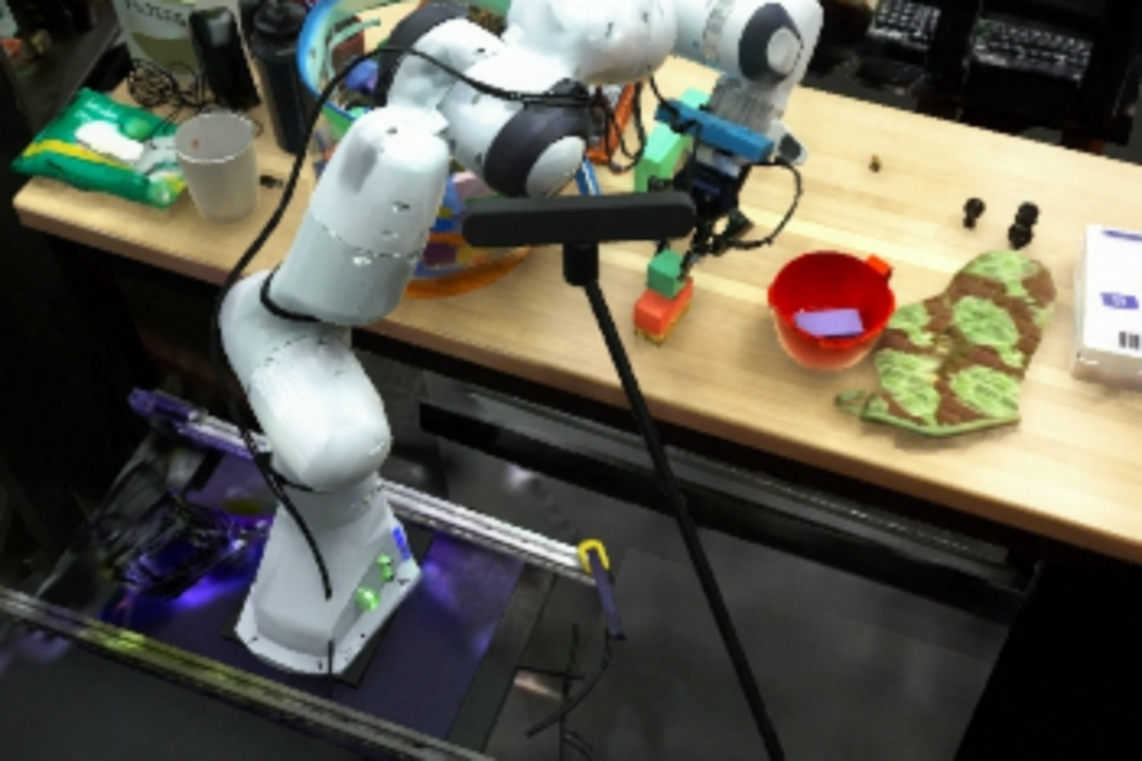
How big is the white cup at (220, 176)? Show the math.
True span ≈ 14.8 cm
Opposite edges: (207, 110), (230, 224)
Apparent span = √((230 − 207)² + (224 − 110)²) = 116 px
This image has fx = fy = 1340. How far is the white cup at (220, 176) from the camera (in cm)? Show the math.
Depth = focal length × true span / apparent span = 1340 × 14.8 / 116 = 171.0 cm
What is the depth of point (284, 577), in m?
1.442
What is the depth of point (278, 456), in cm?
127.3
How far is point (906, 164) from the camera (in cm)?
180.3
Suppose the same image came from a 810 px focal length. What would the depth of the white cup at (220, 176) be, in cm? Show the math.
Depth = focal length × true span / apparent span = 810 × 14.8 / 116 = 103.3 cm
